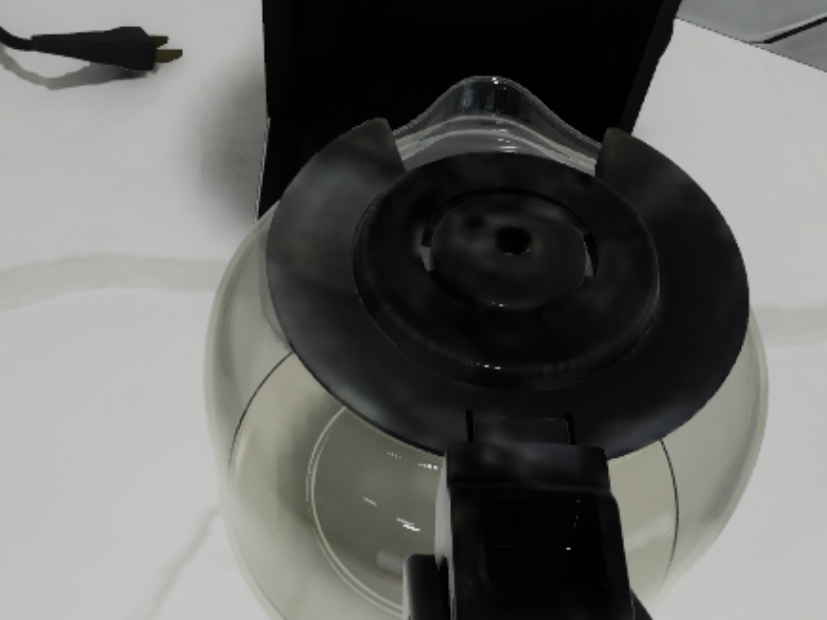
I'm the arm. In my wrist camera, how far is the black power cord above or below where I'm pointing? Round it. Up: 13 cm.
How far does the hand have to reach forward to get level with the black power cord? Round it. 30 cm.
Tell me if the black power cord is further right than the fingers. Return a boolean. False
